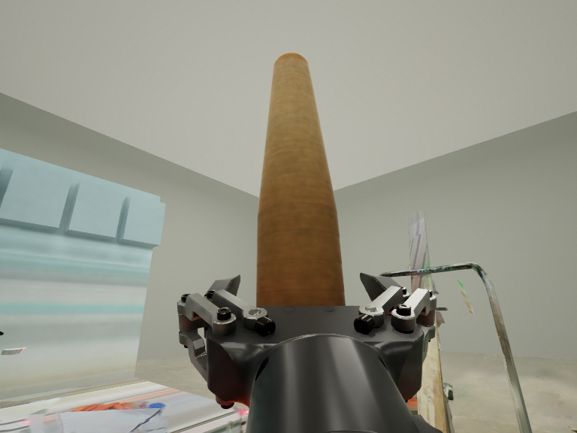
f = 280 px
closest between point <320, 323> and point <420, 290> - Point <320, 323>
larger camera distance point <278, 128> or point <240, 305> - Point <278, 128>
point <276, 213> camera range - 20.9 centimetres
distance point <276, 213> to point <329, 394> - 15.1 centimetres
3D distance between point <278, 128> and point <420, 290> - 16.8 centimetres
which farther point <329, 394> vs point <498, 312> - Point <498, 312>
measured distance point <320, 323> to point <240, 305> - 3.8 centimetres
